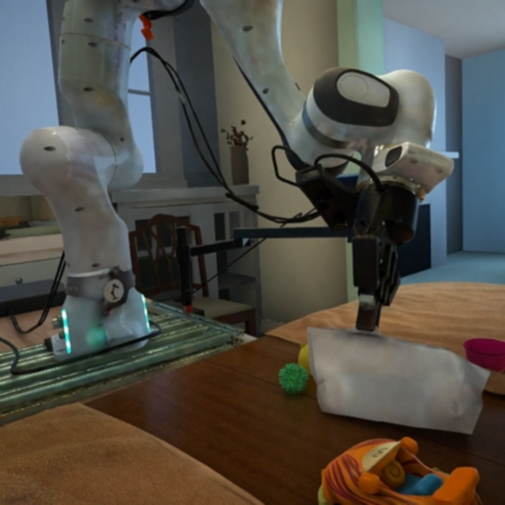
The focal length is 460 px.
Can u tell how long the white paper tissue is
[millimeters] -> The estimated length of the white paper tissue is 187 millimeters.
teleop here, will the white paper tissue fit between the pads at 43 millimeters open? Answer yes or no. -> no
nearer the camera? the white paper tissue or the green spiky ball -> From the camera's viewpoint, the closer of the white paper tissue and the green spiky ball is the white paper tissue.
